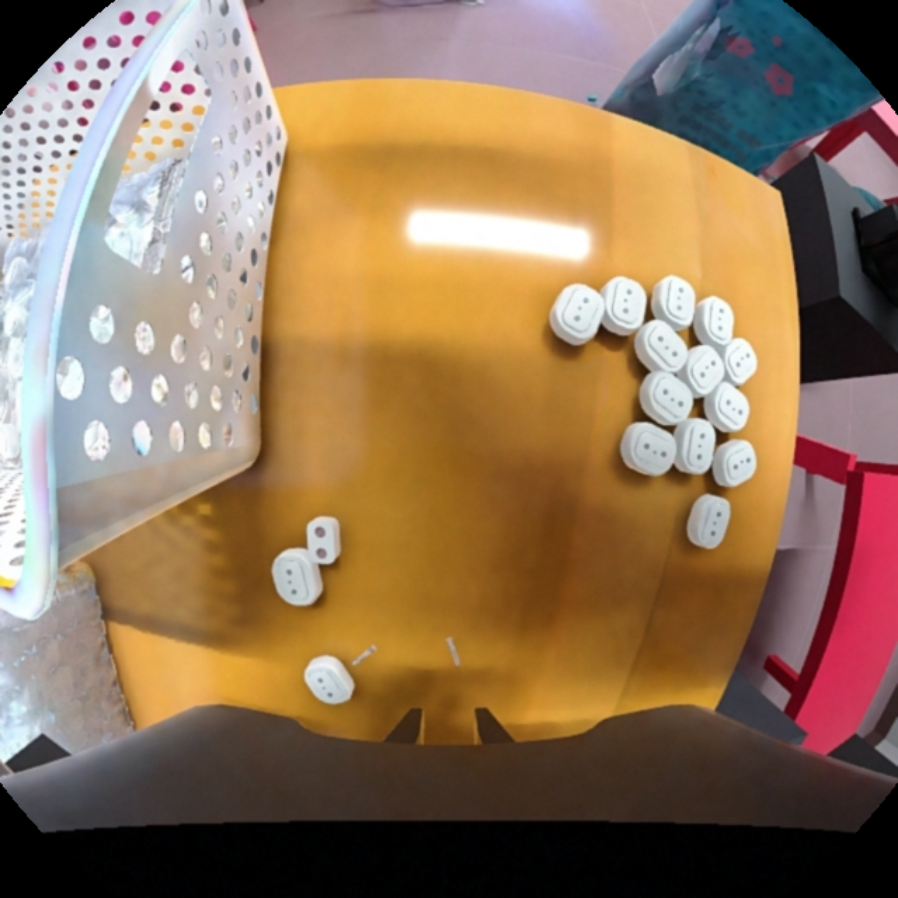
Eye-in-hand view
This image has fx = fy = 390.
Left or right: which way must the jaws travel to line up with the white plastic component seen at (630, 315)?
right
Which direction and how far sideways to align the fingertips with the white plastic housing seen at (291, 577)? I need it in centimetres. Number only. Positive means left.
6.1
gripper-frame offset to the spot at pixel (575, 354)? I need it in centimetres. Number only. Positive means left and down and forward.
-5.0, -12.5, 4.3
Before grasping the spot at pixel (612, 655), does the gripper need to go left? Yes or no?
no
